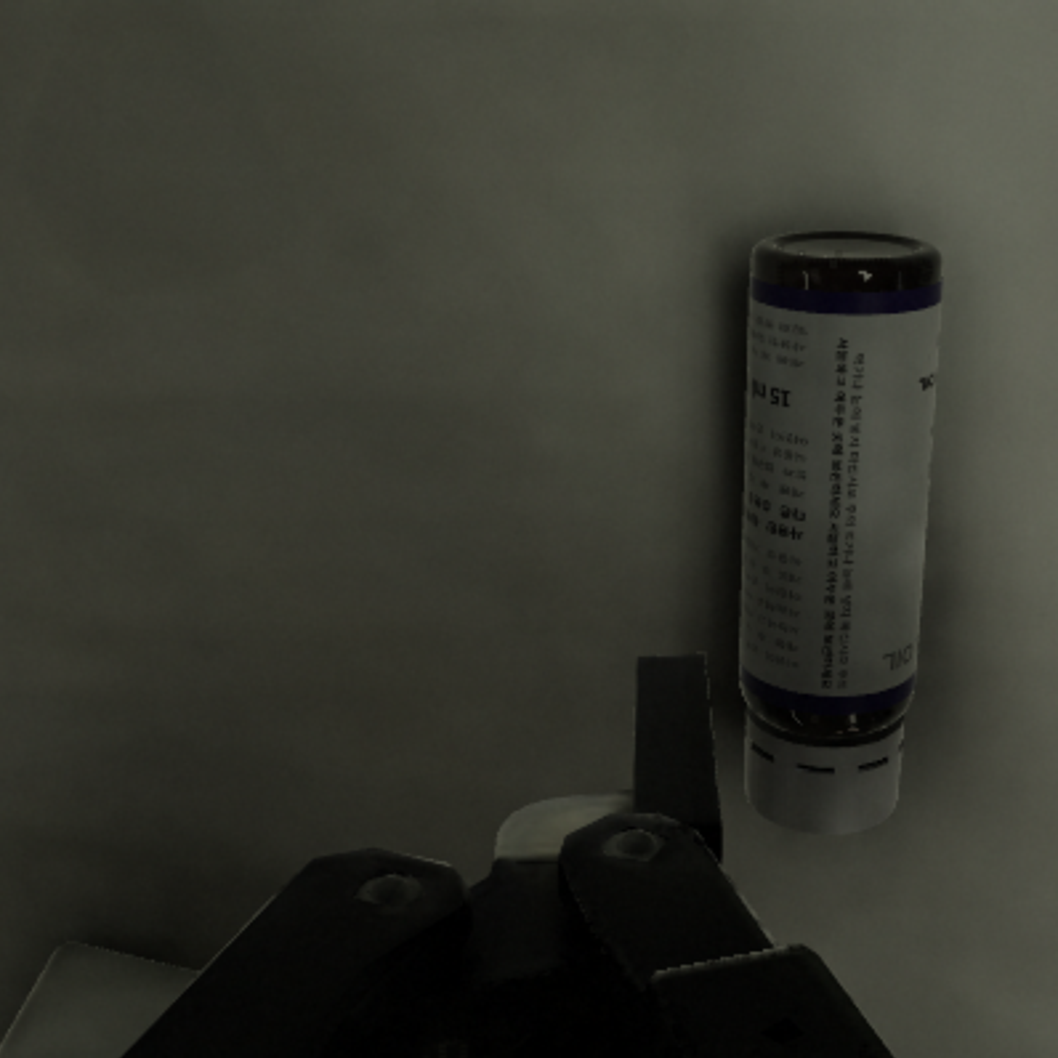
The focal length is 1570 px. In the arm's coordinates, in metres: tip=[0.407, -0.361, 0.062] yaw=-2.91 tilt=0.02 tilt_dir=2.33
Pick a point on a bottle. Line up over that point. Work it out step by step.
Bottle: pixel (859, 607)
Going straight down, the gripper lands at: (869, 617)
Error right in the picture ≈ -0.002 m
Error up in the picture ≈ 0.001 m
Picture right, in the arm's axes = (cos(yaw), sin(yaw)) = (cos(-2.91), sin(-2.91)) = (-0.973, -0.230)
Picture up, in the arm's axes = (-sin(yaw), cos(yaw)) = (0.230, -0.973)
Move = error right × picture right + error up × picture up = -0.002 × (-0.973, -0.230) + 0.001 × (0.230, -0.973) = (0.002, -0.001) m
Goal = tip + move = (0.407, -0.361) + (0.002, -0.001) = (0.409, -0.362) m
Length of the move = √(0.002² + (-0.001)²) = 0.002 m
Lined up to begin with (within 0.02 m)? 0.002 < 0.02, so yes
